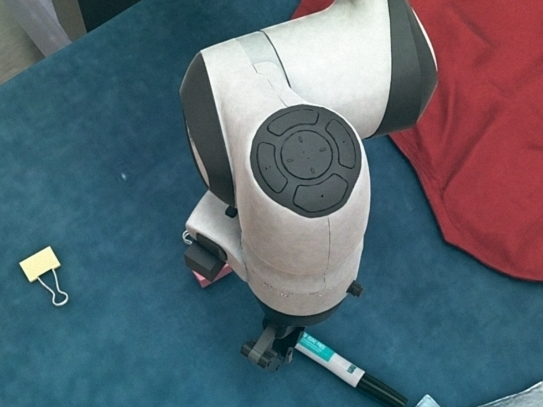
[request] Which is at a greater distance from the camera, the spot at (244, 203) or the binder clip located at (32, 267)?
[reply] the binder clip located at (32, 267)
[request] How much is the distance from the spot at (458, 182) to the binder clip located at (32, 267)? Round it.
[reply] 16 inches
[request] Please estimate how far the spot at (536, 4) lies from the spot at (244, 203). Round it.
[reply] 23 inches
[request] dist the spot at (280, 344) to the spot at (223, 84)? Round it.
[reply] 11 inches
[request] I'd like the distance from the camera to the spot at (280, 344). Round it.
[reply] 36 inches
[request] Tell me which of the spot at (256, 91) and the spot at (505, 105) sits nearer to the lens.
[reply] the spot at (256, 91)
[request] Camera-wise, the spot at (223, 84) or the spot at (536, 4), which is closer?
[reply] the spot at (223, 84)
